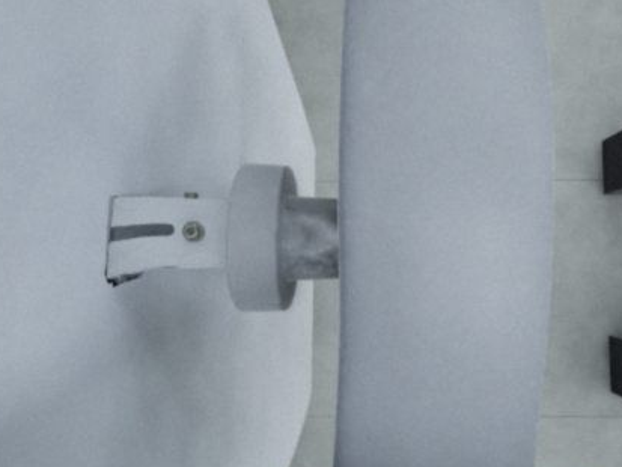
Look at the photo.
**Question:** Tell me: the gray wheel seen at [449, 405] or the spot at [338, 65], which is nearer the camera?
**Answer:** gray wheel seen at [449, 405]

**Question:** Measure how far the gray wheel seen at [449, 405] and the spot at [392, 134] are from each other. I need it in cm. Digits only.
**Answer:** 4.9

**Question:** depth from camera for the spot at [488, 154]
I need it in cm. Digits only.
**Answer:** 8.2

